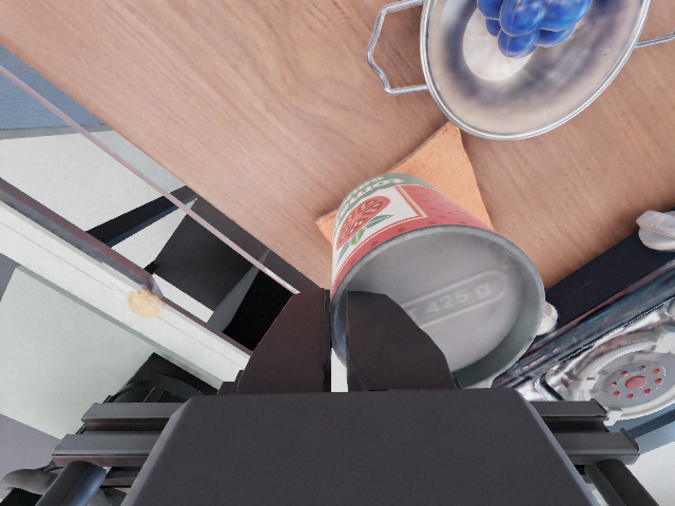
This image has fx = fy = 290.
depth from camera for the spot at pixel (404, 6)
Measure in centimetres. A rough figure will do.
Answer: Around 13 cm.
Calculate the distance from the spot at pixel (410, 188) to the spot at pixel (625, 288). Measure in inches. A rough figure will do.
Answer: Close to 7 in.
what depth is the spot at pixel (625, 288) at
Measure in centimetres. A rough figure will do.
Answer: I'd estimate 18 cm.
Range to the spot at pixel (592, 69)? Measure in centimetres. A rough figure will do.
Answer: Roughly 14 cm from the viewpoint.
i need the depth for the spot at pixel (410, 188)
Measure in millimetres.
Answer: Its depth is about 116 mm.
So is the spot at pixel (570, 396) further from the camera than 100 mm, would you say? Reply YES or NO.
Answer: YES.
